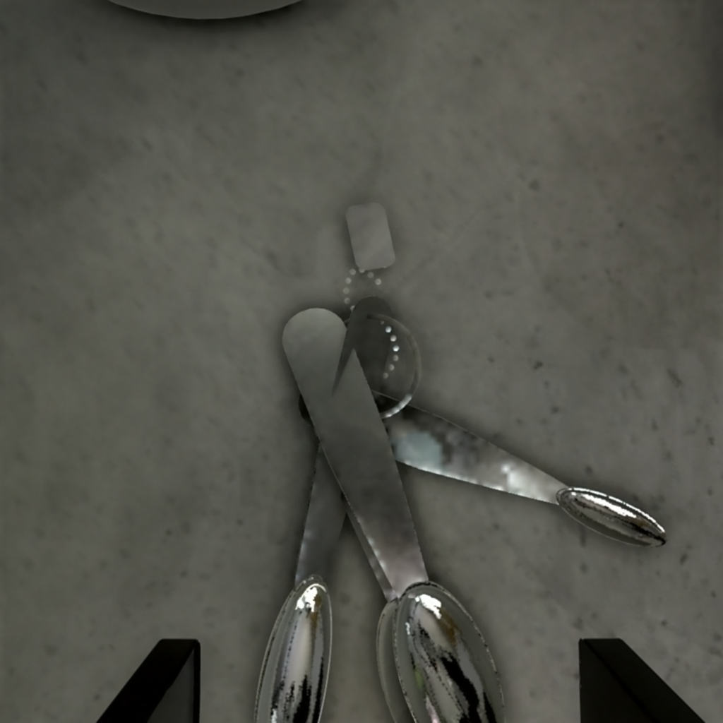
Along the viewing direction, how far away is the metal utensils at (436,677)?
Around 9.8 cm
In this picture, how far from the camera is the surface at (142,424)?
Around 10.3 cm
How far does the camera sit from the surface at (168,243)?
Around 10.5 cm
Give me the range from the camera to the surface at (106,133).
Around 10.5 cm
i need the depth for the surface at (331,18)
Around 10.7 cm
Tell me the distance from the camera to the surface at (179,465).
Around 10.3 cm
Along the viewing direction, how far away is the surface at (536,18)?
Around 10.8 cm
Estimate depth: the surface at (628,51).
Around 10.8 cm
